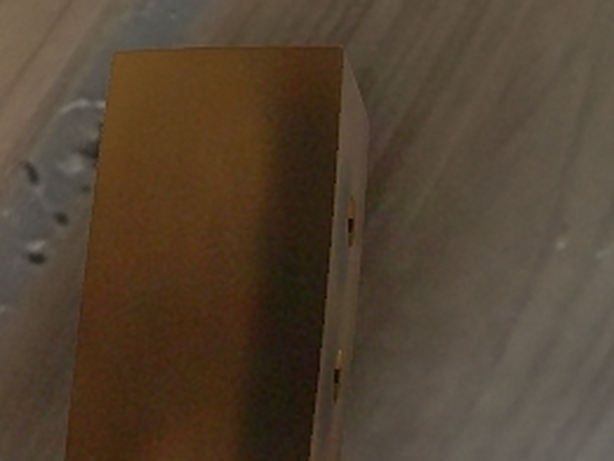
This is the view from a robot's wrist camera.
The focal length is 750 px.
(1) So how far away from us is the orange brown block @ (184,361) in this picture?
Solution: The distance from the camera to the orange brown block @ (184,361) is 4.4 inches.
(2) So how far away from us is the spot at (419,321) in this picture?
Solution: The distance from the camera to the spot at (419,321) is 5.7 inches.
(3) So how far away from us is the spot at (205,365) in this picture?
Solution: The distance from the camera to the spot at (205,365) is 4.4 inches.
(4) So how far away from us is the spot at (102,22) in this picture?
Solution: The distance from the camera to the spot at (102,22) is 6.8 inches.
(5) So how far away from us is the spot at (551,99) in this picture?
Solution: The distance from the camera to the spot at (551,99) is 5.8 inches.
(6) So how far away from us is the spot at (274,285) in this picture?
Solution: The distance from the camera to the spot at (274,285) is 4.4 inches.
